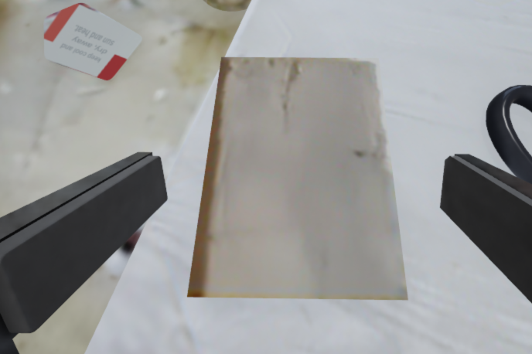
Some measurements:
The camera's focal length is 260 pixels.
Please work out how wide the brown block is. In cm, please. Leave out the unit. 6.8
What's the distance from my viewpoint to the brown block in cm? Leave out the unit. 8.9
